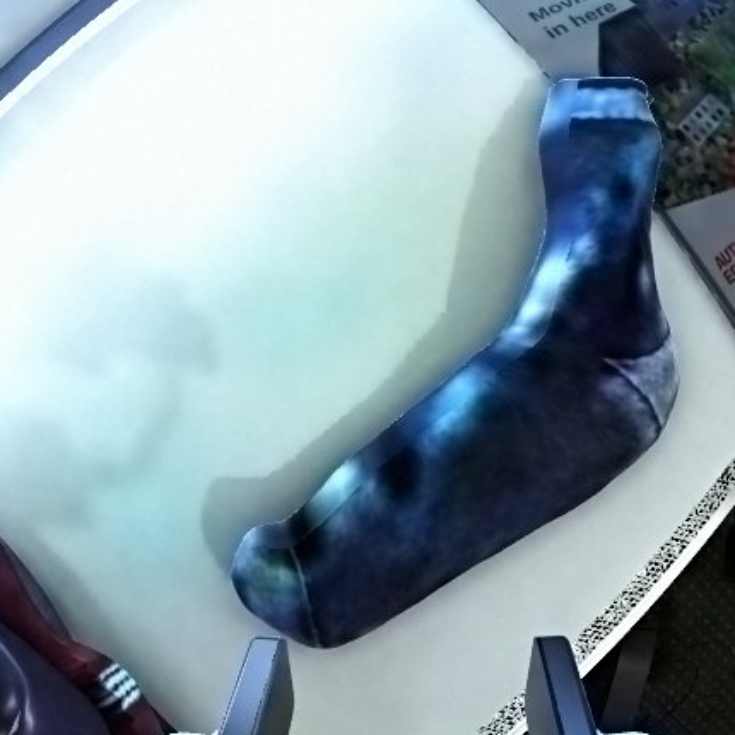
What is the depth value of the dark sock seen at (395, 511)? Give it in centimeters. Tell me briefly.
=> Close to 23.8cm.
I want to know how far the spot at pixel (689, 163) is from the camera. Give it in centimeters. Answer in a sentence.
=> It's roughly 26.9cm from the lens.
Estimate the distance from the camera to the spot at pixel (691, 33). Give it in centimeters. Answer in a sentence.
=> Its depth is about 27.9cm.
Along the viewing direction, how far away is the spot at pixel (298, 479)? Give it in centimeters. Tell me briefly.
=> 26.2cm or so.
Could you figure out which of the spot at pixel (356, 69) and the spot at pixel (522, 404) is farther away? Tell me briefly.
=> Looks like the spot at pixel (356, 69).
Where along the depth axis is the spot at pixel (132, 375), counting from the camera? Give it in centimeters. Tell me briefly.
=> Maybe 27.1cm.
depth from camera for the spot at pixel (455, 110)
Give it in centimeters. Tell me briefly.
=> About 28.1cm.
Please determine how far apart the spot at pixel (298, 479) and the dark sock seen at (395, 511) are. Give it in centimeters. Tell me briefly.
=> Close to 4.9cm.
